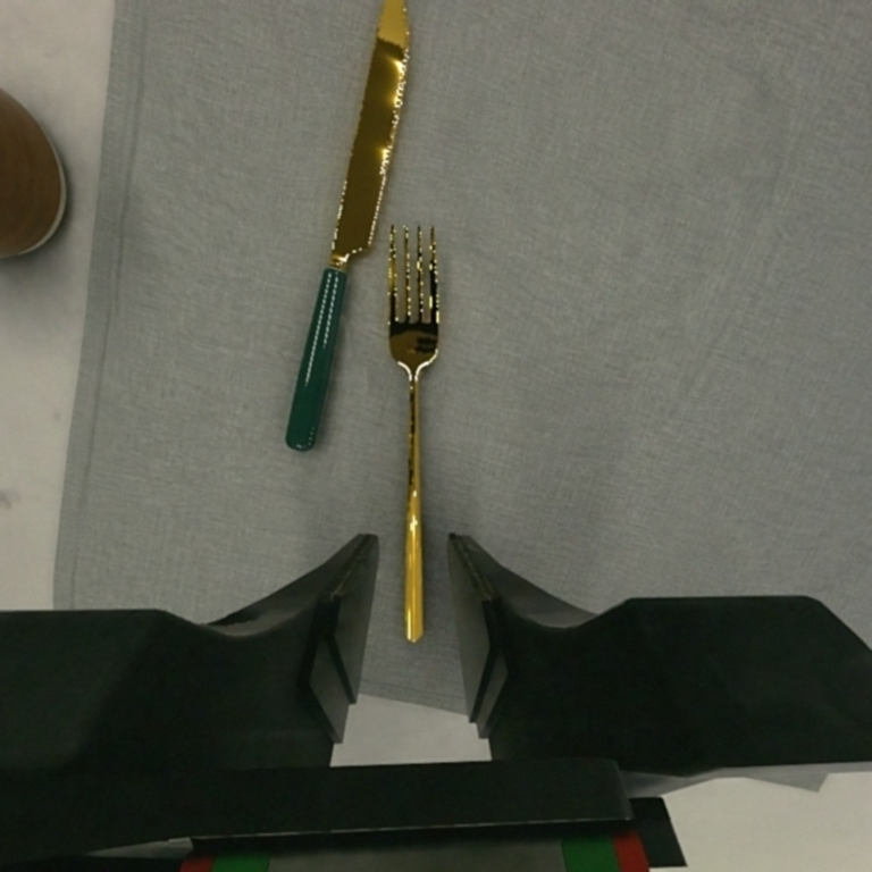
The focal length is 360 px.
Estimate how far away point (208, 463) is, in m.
0.183
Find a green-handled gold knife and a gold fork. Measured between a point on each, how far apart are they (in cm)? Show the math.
Green-handled gold knife: at (391, 70), depth ~ 14.6 cm
Gold fork: at (412, 354), depth ~ 17.0 cm
Difference in the image plane ~ 11.0 cm
Depth difference = 17.0 - 14.6 = 2.4 cm
Distance = sqrt(difference in the image plane**2 + depth difference**2) = sqrt(11.0**2 + 2.4**2) = 11.3 cm
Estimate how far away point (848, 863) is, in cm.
26.6
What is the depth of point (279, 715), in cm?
6.1
